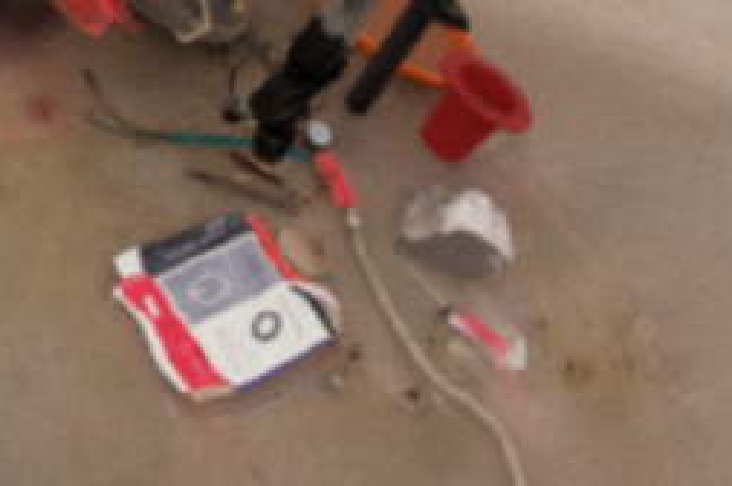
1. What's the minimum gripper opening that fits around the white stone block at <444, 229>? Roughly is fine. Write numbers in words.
Twenty-three centimetres.
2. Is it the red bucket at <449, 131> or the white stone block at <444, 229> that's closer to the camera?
The white stone block.
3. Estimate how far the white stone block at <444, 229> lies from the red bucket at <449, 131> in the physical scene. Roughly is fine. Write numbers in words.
Thirty-five centimetres.
